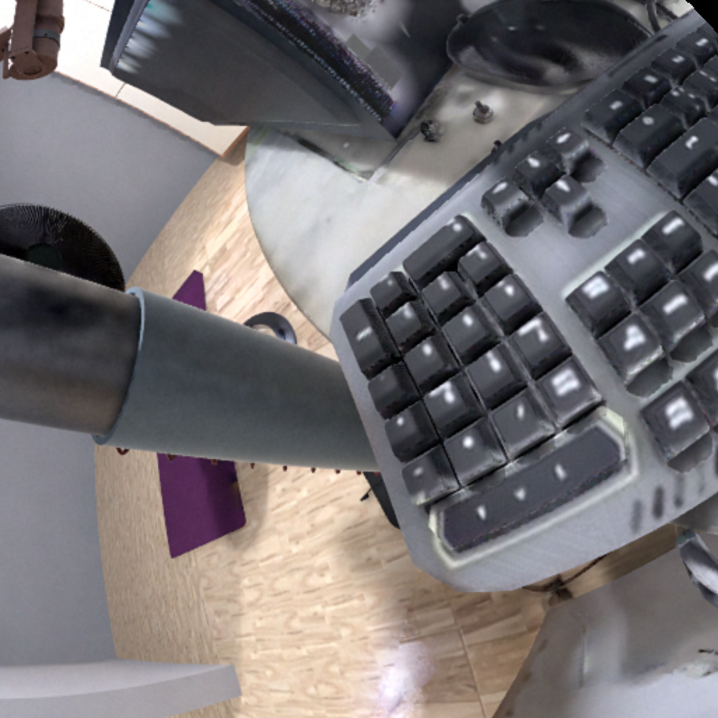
From the lens, the cable near (692, 553) is about 3.2 inches away.
From the camera's viewpoint, the closer of the spot at pixel (137, 352) and the black mouse near (528, 37) is the black mouse near (528, 37).
The black mouse near (528, 37) and the spot at pixel (505, 480) are 8.7 inches apart.
Measured from the camera, the spot at pixel (505, 480) is 4.6 inches away.
